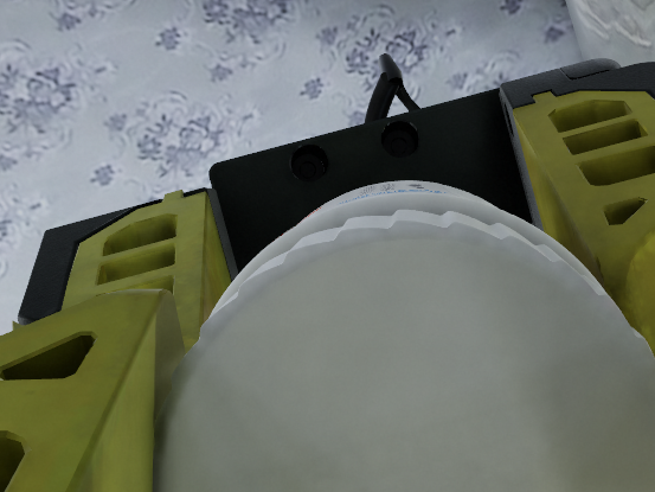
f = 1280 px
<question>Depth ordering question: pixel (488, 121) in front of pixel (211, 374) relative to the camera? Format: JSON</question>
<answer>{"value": false}</answer>
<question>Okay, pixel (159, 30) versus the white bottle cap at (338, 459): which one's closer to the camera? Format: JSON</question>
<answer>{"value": "white bottle cap at (338, 459)"}</answer>
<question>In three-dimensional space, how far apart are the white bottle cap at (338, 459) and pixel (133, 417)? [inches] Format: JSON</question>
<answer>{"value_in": 0.6}</answer>
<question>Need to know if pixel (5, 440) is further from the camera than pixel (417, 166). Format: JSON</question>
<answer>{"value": false}</answer>
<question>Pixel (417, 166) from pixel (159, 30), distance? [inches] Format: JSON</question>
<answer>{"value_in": 20.5}</answer>
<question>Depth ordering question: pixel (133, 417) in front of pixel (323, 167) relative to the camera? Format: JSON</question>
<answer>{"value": true}</answer>
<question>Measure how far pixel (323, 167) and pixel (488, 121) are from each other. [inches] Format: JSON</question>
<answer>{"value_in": 1.2}</answer>
